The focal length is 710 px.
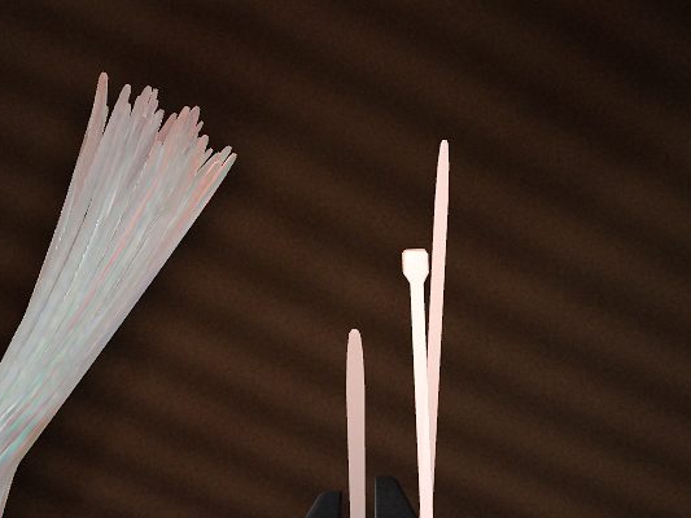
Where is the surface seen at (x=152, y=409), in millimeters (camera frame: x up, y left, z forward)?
(-29, 37, 135)

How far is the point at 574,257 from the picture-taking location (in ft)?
0.407

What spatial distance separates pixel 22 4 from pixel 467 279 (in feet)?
0.288

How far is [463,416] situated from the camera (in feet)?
0.435

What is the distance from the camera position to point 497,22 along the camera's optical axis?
0.115 m

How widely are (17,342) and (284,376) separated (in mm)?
46

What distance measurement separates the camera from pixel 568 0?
0.372ft

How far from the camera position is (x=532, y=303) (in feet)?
0.415

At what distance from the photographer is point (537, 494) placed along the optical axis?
0.136 metres

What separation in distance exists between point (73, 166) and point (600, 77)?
0.090 m

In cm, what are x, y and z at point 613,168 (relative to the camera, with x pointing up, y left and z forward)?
(1.5, -4.5, 12.0)

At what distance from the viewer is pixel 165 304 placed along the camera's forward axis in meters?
0.129

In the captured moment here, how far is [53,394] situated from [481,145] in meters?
0.083

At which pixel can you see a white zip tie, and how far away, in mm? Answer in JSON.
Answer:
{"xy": [415, 268], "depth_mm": 118}

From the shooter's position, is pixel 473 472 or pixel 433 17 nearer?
pixel 433 17

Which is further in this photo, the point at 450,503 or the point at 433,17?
the point at 450,503

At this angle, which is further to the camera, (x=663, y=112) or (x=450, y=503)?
(x=450, y=503)

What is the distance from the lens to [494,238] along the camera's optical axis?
4.87 inches
